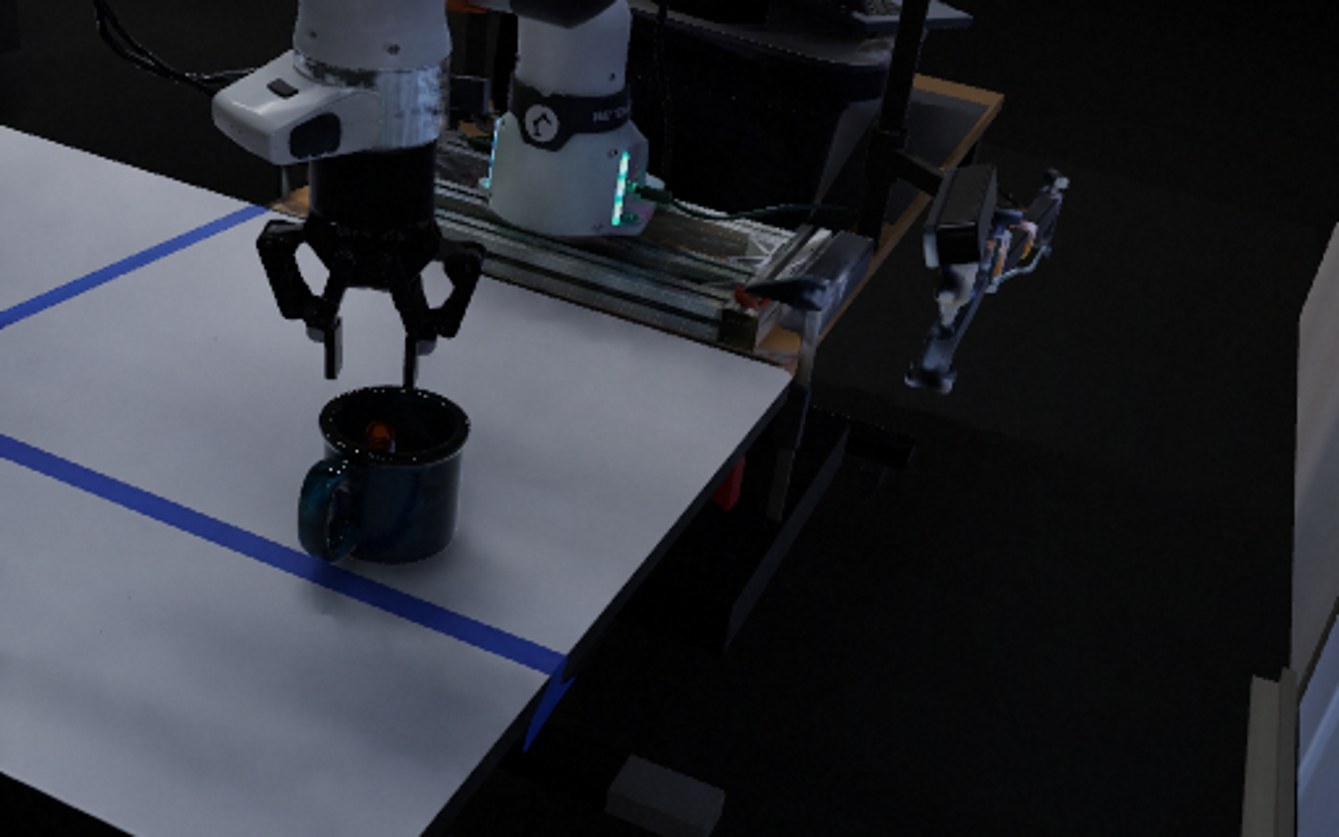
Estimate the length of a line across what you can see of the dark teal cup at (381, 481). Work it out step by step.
True size ≈ 13.1 cm
Endpoints: (371, 562), (395, 384)
Apparent size = √((395 − 371)² + (562 − 384)²) = 180 px
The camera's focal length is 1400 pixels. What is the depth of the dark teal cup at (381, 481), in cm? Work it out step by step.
Distance = focal length × true size / apparent size = 1400 × 13.1 / 180 = 101.9 cm
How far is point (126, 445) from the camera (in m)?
1.075
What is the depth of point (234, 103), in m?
0.770
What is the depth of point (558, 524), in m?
1.065
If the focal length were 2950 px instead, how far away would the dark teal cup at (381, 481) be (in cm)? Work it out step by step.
Distance = focal length × true size / apparent size = 2950 × 13.1 / 180 = 214.7 cm
